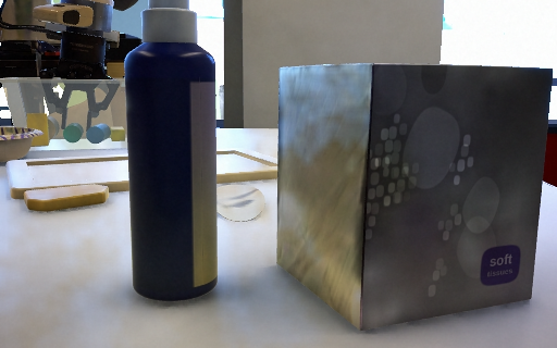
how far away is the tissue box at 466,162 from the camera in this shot 291 mm
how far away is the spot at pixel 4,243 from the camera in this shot 423 mm
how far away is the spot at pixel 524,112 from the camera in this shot 300 mm
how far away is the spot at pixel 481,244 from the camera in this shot 304 mm
